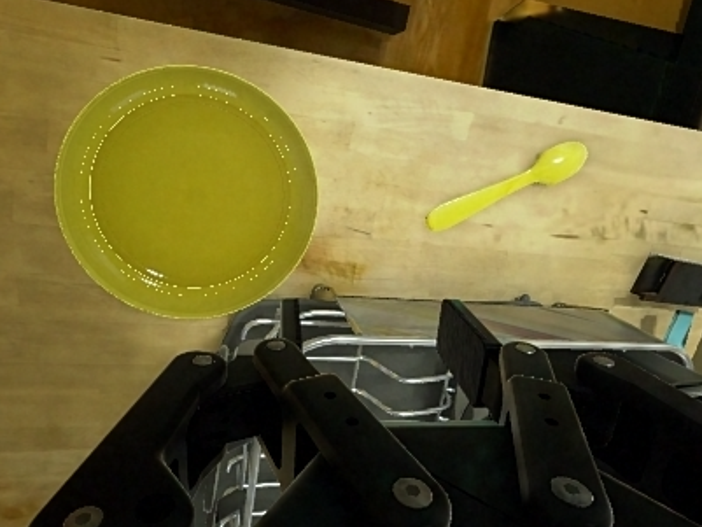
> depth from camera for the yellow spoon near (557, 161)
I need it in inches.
Estimated at 15.8 in.
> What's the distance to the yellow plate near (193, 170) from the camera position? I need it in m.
Maybe 0.343 m.
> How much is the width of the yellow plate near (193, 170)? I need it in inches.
My estimate is 7.4 in.
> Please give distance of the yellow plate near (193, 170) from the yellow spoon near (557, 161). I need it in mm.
Around 312 mm.
